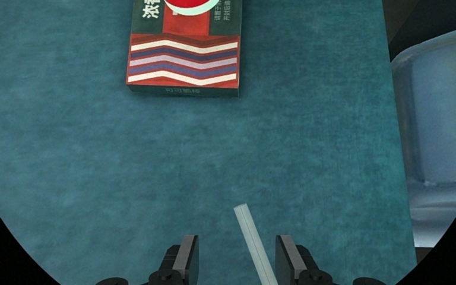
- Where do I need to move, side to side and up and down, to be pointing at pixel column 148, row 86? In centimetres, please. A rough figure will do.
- 7 centimeters left, then 9 centimeters up.
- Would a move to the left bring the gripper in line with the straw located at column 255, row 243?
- No.
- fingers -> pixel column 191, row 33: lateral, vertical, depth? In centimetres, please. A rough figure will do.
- 4 centimeters left, then 13 centimeters up, then 15 centimeters forward.
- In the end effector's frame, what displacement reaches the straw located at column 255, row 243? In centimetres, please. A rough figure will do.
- 2 centimeters right, then 3 centimeters down, then 8 centimeters forward.
